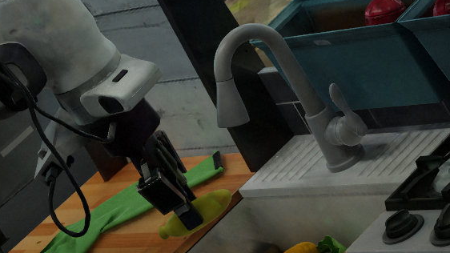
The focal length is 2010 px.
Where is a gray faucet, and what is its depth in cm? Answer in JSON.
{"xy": [230, 114], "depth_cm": 232.3}
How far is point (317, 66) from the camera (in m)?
2.39
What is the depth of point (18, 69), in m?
2.24
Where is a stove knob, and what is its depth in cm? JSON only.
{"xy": [396, 228], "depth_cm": 210.9}
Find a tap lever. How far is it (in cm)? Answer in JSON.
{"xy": [349, 135], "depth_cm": 235.3}
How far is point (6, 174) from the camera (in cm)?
303.5
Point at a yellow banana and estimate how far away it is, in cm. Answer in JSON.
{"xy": [204, 203], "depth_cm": 234.8}
